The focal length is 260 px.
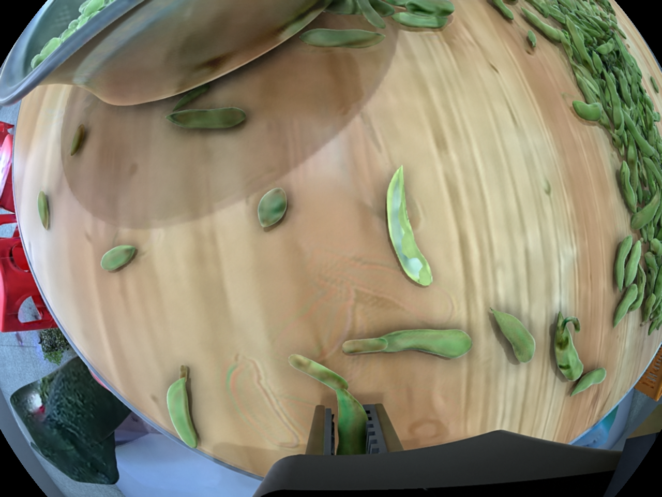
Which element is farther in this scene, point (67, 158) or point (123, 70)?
point (67, 158)

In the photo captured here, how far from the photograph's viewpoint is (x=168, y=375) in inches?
4.09

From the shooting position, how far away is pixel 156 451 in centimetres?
83.0

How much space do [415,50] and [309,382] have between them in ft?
0.571

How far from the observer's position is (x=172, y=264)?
10.5 cm

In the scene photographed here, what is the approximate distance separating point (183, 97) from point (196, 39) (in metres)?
0.043

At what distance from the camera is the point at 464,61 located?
0.106 metres

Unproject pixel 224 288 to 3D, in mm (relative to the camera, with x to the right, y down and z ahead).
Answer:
(-46, 17, 105)

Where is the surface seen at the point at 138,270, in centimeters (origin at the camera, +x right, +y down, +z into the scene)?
(-9.6, 1.1, 10.5)

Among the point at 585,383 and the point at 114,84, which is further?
the point at 585,383

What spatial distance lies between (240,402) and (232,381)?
0.038 ft

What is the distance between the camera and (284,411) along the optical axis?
0.103 metres

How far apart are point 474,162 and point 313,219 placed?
0.262 ft

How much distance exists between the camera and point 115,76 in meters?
0.066

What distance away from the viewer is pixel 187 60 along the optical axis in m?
0.078

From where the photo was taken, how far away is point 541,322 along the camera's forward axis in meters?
0.103
